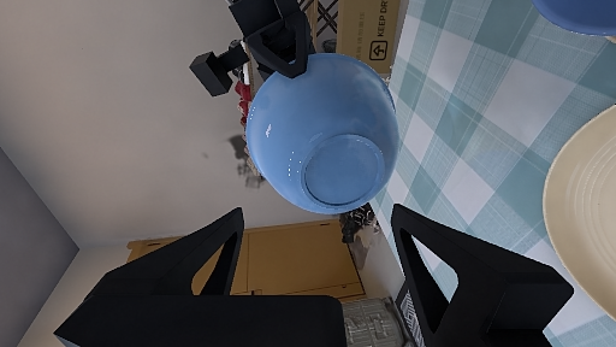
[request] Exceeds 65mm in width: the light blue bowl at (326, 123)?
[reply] Yes
